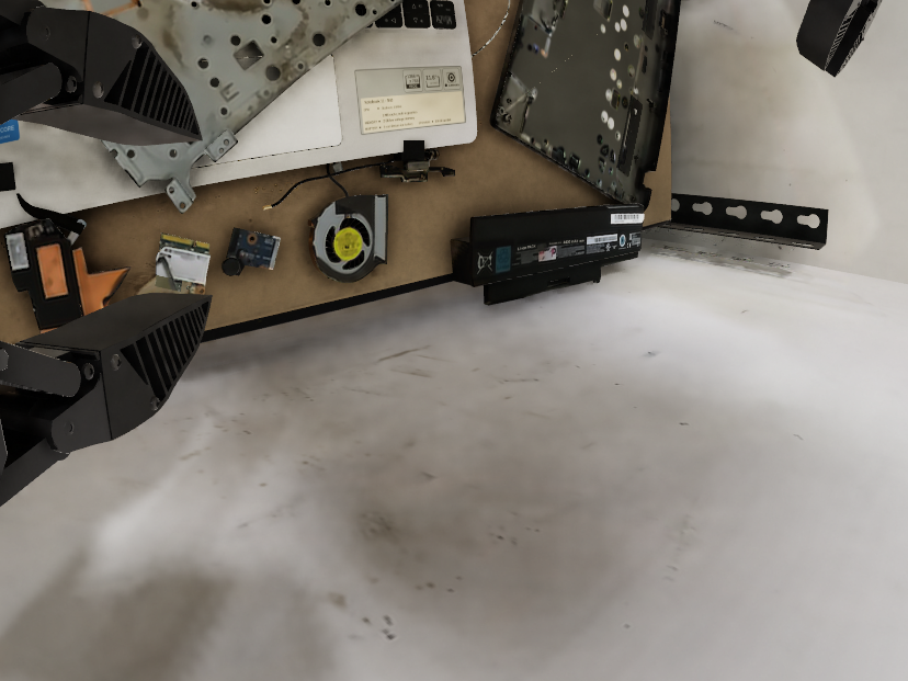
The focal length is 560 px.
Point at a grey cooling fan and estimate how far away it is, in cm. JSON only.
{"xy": [345, 222], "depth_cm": 30.6}
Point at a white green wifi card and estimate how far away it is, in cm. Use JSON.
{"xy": [178, 260], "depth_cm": 25.9}
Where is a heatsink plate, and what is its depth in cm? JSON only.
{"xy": [53, 283], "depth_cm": 22.0}
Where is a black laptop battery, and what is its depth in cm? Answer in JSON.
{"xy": [577, 238], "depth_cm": 40.3}
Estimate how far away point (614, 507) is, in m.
0.164
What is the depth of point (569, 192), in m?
0.423
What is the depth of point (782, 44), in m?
0.434
